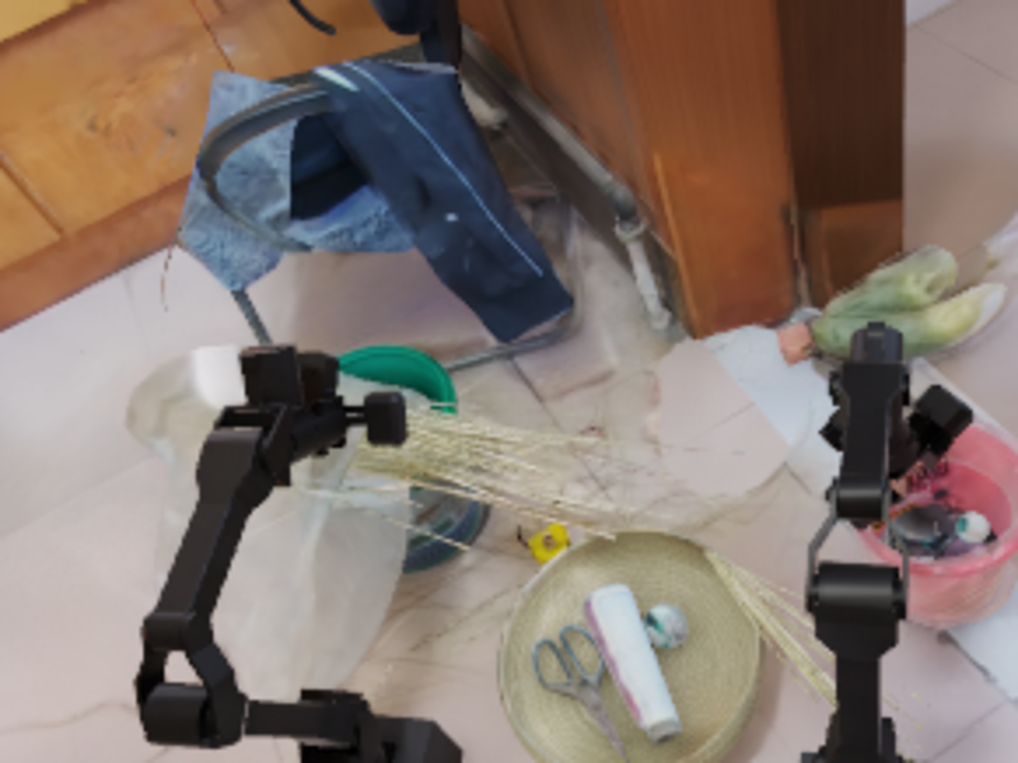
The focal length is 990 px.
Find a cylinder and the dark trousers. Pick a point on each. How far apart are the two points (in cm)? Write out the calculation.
Cylinder: at (613, 628), depth ≈ 131.0 cm
Dark trousers: at (477, 222), depth ≈ 134.8 cm
Difference in the image plane ≈ 57.8 cm
Depth difference = 134.8 − 131.0 = 3.8 cm
Total distance = √(difference in the image plane² + depth difference²) = √(57.8² + 3.8²) = 57.9 cm
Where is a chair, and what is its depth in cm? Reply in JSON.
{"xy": [236, 159], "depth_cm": 155.5}
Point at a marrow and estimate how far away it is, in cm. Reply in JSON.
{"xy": [911, 267], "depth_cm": 157.3}
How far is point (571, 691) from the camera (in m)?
1.309
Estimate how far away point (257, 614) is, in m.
1.449
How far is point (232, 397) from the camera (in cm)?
143.2
